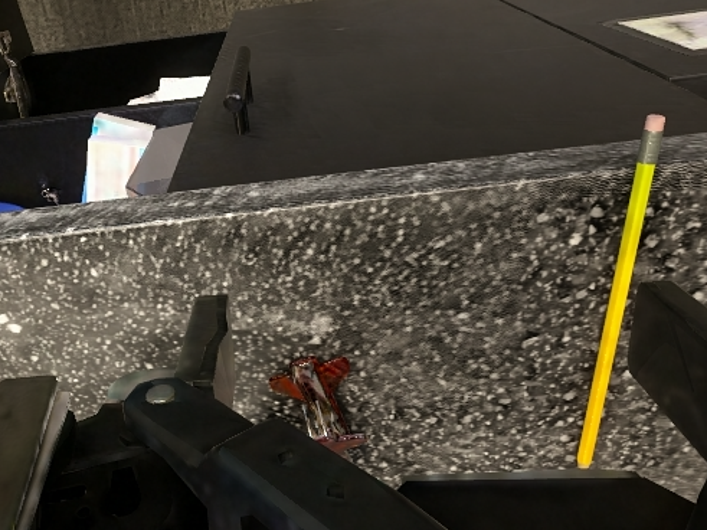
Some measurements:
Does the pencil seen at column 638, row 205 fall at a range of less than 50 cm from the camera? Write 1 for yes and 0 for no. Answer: 1
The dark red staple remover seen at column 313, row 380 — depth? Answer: 35.4 cm.
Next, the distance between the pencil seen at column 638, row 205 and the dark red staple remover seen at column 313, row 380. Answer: 16.3 cm.
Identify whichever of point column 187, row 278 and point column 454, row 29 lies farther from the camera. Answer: Point column 454, row 29.
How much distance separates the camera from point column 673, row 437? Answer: 39.4 cm.
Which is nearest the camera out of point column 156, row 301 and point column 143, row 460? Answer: Point column 143, row 460.
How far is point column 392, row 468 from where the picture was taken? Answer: 38.9 cm.
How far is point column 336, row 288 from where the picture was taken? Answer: 33.8 cm.
